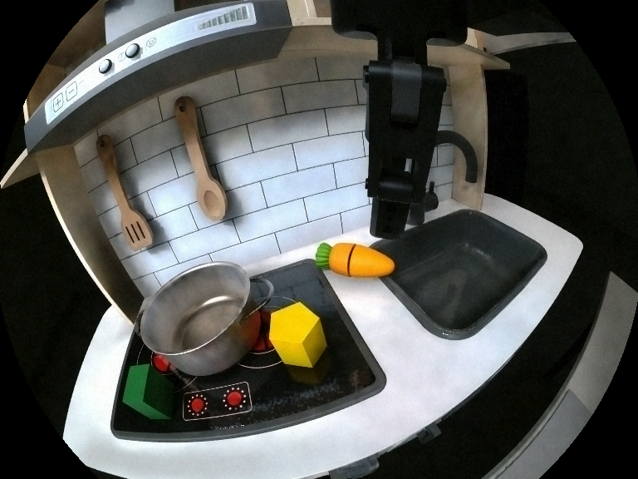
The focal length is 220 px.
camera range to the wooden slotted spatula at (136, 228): 214 mm
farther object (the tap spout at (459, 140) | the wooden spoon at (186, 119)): The tap spout
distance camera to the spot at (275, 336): 148 mm
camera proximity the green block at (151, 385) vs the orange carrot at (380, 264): The green block
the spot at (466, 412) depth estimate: 424 mm
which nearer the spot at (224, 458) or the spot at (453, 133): The spot at (224, 458)
